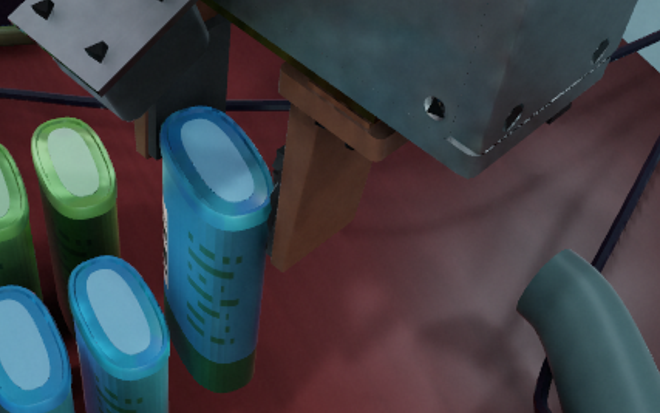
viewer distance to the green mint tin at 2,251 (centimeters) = 30.5
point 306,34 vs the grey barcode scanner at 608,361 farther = grey barcode scanner at 608,361
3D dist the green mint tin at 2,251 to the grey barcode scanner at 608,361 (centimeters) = 18.5
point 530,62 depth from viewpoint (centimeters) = 17.0
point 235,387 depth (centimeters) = 30.3
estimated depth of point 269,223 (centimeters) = 25.2
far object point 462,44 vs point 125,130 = point 125,130
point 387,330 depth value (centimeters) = 38.5
